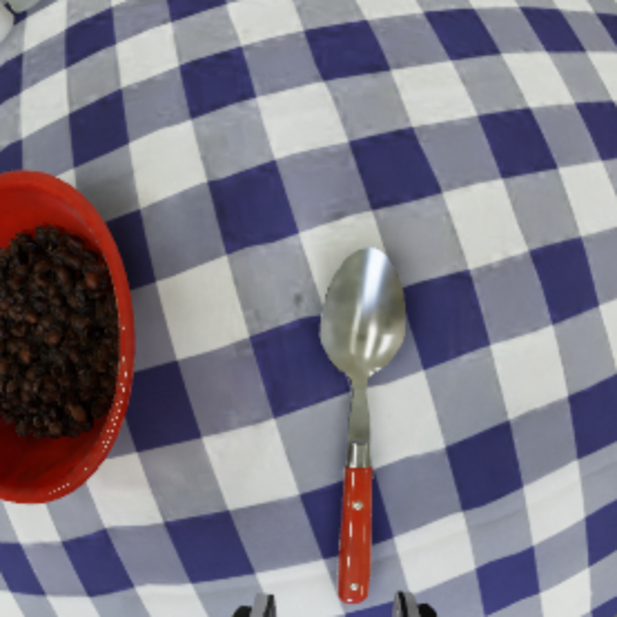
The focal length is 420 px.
Q1. Quick check: fingertips to the red bowl @ [30, 464], along the approach axis, how far?
A1. 40mm.

Q2. Quick check: fingertips to the spoon @ [373, 341], along the approach axis, how far?
A2. 70mm.

Q3. Quick check: fingertips to the spot at [136, 36], along the approach axis, how far?
A3. 64mm.

Q4. Quick check: fingertips to the spot at [575, 464], along the approach axis, how far?
A4. 78mm.

Q5. Quick check: fingertips to the spot at [154, 16], along the approach axis, how far?
A5. 63mm.

Q6. how much to move the arm left or right and up or down so it lines up with the spoon @ [373, 341]
A6. Right 20mm, up 103mm.

Q7. how much sideways and how much vertical for the gripper to target the spot at [154, 16]
A7. Left 121mm, up 321mm.

